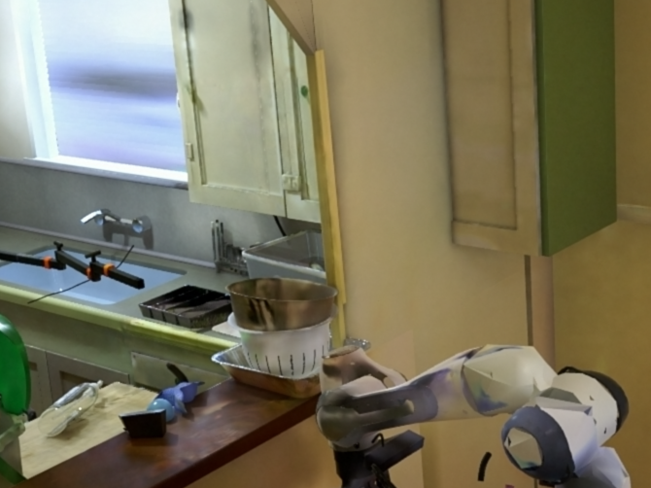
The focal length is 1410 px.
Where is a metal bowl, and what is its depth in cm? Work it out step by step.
Location: (273, 313)
Edge pixels: (231, 304), (332, 304)
Apparent size = 332 - 231 = 101 px
Actual size ≈ 23.2 cm
Distance from the camera = focal length × actual size / apparent size = 1410 × 23.2 / 101 = 323.9 cm
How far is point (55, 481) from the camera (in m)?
2.967
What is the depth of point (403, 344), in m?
3.574
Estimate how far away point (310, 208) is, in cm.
398.5
